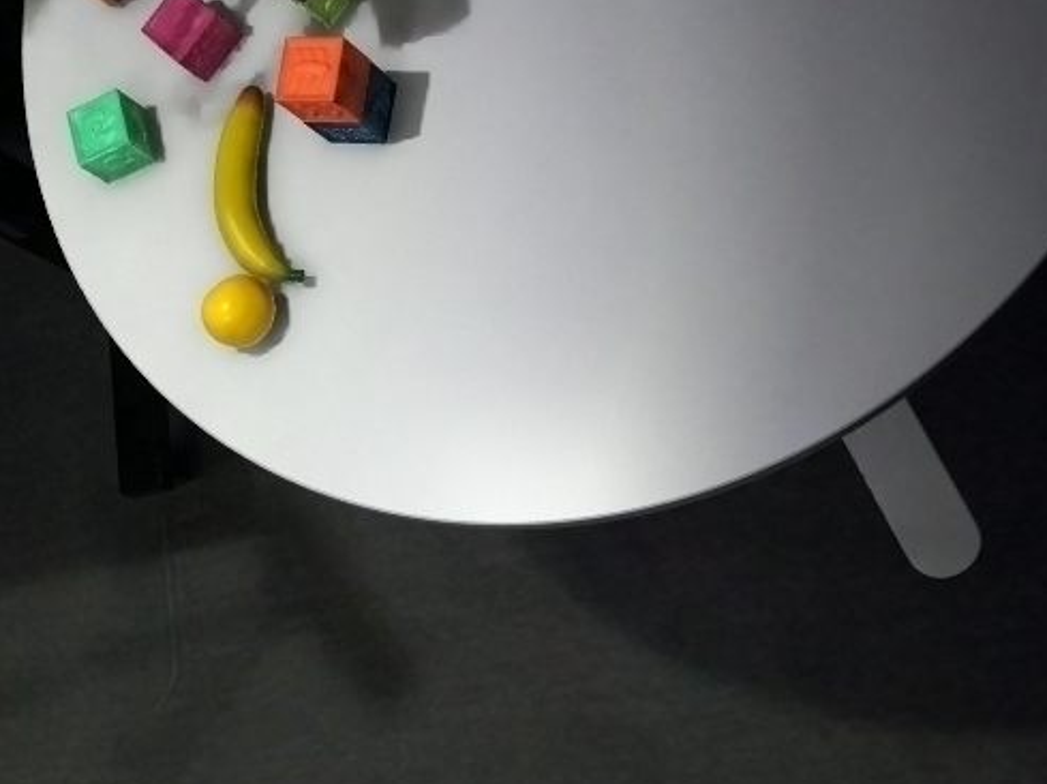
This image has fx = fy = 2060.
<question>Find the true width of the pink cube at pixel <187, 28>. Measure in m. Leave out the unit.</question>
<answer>0.07</answer>
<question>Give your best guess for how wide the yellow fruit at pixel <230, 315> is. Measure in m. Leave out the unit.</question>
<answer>0.06</answer>
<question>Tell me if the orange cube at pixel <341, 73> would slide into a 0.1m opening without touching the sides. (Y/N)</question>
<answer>Y</answer>
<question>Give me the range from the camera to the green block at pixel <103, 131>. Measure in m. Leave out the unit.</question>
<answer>1.78</answer>
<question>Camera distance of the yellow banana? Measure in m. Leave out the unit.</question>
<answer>1.71</answer>
